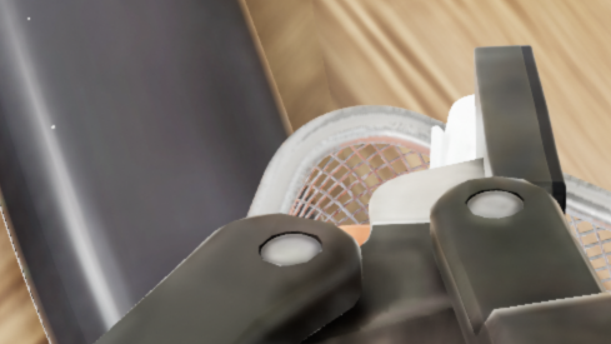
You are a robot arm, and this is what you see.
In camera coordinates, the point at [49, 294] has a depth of 28cm.
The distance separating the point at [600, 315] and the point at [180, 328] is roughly 3cm.
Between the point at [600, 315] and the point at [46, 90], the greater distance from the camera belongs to the point at [46, 90].
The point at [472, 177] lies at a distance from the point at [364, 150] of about 20cm.
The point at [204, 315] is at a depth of 11cm.
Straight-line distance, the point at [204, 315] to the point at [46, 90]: 19cm.
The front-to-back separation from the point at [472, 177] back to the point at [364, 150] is 20cm.
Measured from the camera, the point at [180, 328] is 11cm away.
